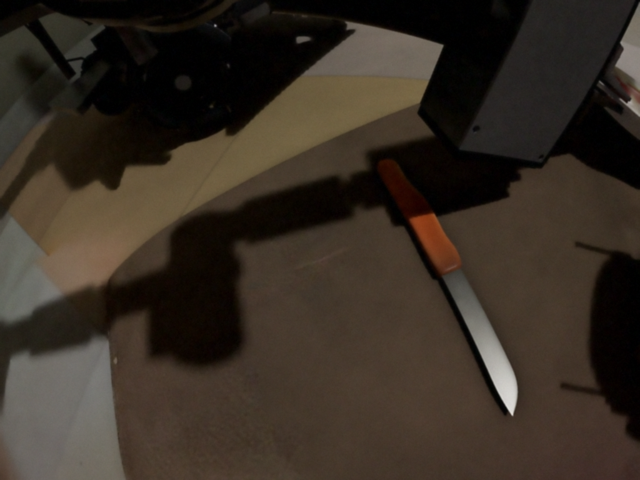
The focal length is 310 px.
Question: What's the z-distance of the spot at pixel (607, 437) from the camera? In inches, please.
Answer: 3.9

Question: What depth would a depth sensor at the camera report for the orange handled kitchen knife at (442, 254)? In inches, please.
Answer: 7.1

Question: The spot at pixel (327, 370) is how far from the camera? In inches, please.
Answer: 6.8

